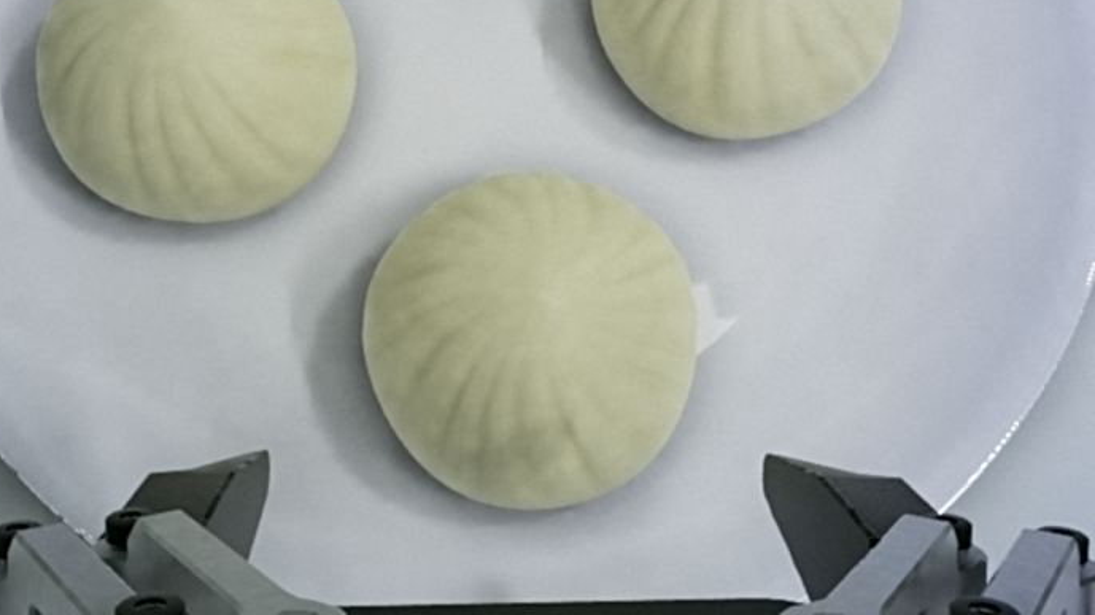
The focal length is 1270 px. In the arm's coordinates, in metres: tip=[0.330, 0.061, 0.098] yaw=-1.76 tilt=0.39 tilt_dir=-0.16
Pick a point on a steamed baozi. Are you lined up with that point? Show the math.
Steamed baozi: pixel (514, 282)
Going straight down, the gripper lands at: (508, 474)
Offset right in the image ≈ 0.001 m
Offset up in the image ≈ 0.038 m
Image right, in the arm's axes = (cos(yaw), sin(yaw)) = (cos(-1.76), sin(-1.76)) = (-0.188, -0.982)
Image up, in the arm's axes = (-sin(yaw), cos(yaw)) = (0.982, -0.188)
Move = offset right × image right + offset up × image up = 0.001 × (-0.188, -0.982) + 0.038 × (0.982, -0.188) = (0.037, -0.008) m
Target = tip + move = (0.330, 0.061) + (0.037, -0.008) = (0.367, 0.053) m
Distance to move = √(0.037² + (-0.008)²) = 0.038 m
Lined up (within 0.02 m)? 0.038 ≥ 0.02, so no
